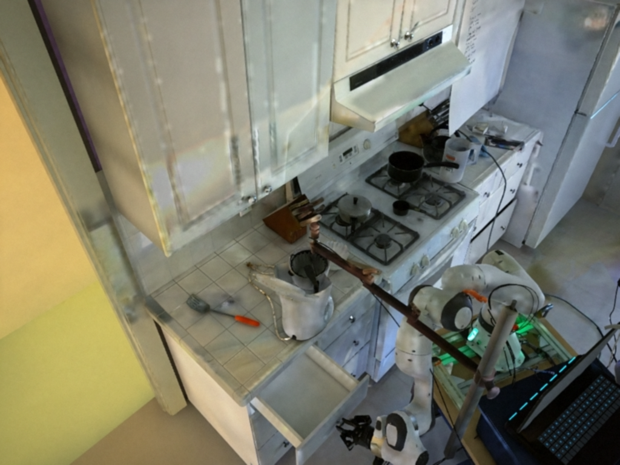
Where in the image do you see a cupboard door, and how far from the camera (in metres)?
[211, 169], 1.432 metres

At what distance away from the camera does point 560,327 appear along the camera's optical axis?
2.934 metres

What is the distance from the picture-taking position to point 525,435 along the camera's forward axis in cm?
139.0

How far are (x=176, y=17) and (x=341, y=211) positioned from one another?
4.135 feet

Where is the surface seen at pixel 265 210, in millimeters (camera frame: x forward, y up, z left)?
(2262, 105, 212)

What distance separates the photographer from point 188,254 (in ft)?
6.613

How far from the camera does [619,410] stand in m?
1.442

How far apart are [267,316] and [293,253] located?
321mm

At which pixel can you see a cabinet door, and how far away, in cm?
(289, 117), 157.5 cm

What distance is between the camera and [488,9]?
7.299 ft

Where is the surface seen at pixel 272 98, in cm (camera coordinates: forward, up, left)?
(147.3, 41.5, 11.7)

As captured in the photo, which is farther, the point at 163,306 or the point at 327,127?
the point at 163,306

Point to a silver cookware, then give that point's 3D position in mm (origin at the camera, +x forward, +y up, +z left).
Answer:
(358, 208), at (2210, 111, -223)

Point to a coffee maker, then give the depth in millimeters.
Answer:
(312,317), 1713 millimeters

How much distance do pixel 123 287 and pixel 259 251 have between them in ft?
1.957

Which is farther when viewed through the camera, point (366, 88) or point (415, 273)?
point (415, 273)

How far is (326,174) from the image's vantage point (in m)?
2.268

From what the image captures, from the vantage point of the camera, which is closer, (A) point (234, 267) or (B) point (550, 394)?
(B) point (550, 394)

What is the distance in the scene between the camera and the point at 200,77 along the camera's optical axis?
123.2 cm

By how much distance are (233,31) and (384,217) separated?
1.288 metres

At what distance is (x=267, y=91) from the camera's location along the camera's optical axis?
1446 millimetres
